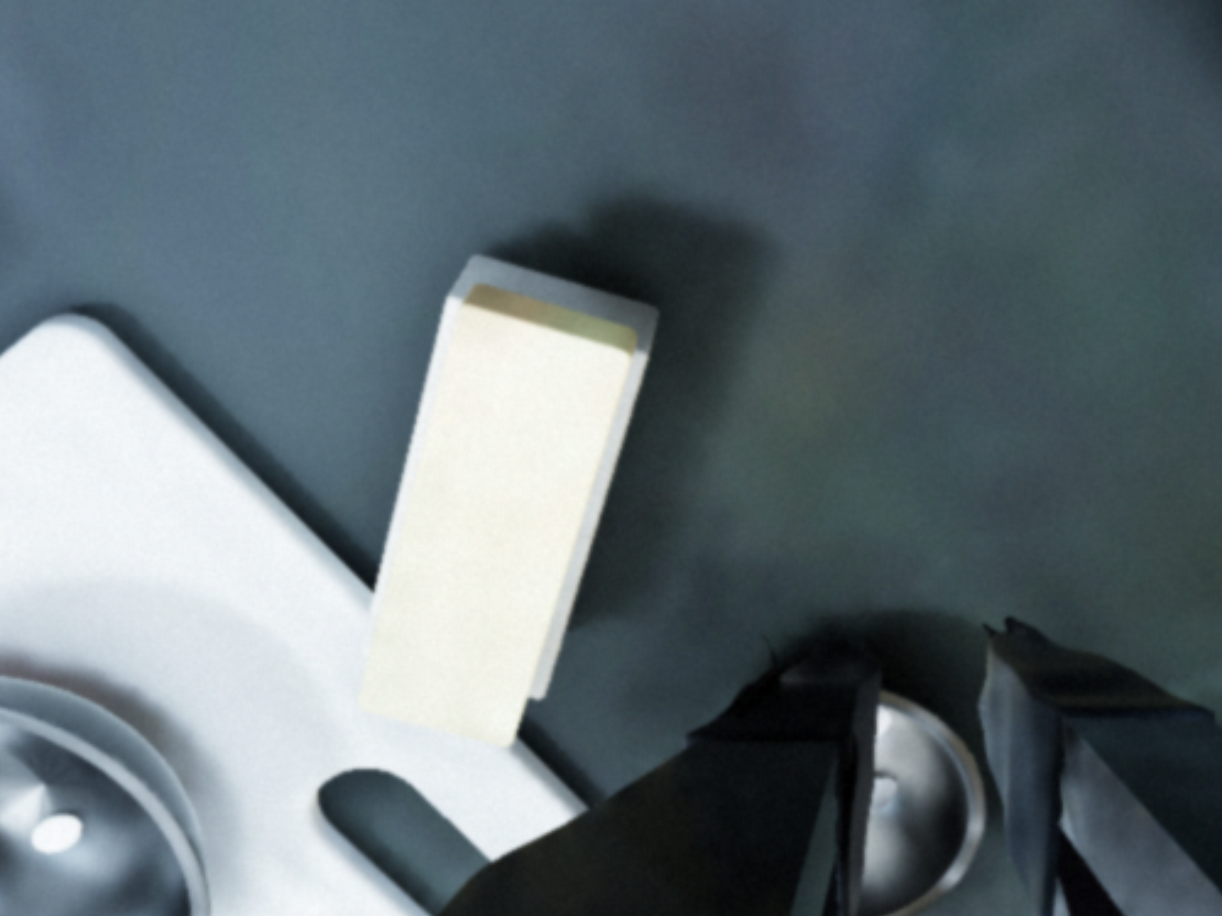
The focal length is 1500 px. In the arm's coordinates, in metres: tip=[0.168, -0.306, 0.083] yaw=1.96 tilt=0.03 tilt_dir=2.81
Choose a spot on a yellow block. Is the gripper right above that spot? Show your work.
Yellow block: pixel (498, 410)
Going straight down, the gripper lands at: (874, 273)
Gap right in the image ~ -0.058 m
Gap up in the image ~ -0.011 m
Image right, in the arm's axes = (cos(yaw), sin(yaw)) = (cos(1.96), sin(1.96)) = (-0.379, 0.925)
Image up, in the arm's axes = (-sin(yaw), cos(yaw)) = (-0.925, -0.379)
Move = gap right * image right + gap up * image up = -0.058 * (-0.379, 0.925) + (-0.011) * (-0.925, -0.379) = (0.032, -0.049) m
Goal = tip + move = (0.168, -0.306) + (0.032, -0.049) = (0.200, -0.355) m
Length of the move = sqrt(0.032**2 + (-0.049)**2) = 0.059 m
Lined up (within 0.02 m)? 0.059 >= 0.02, so no
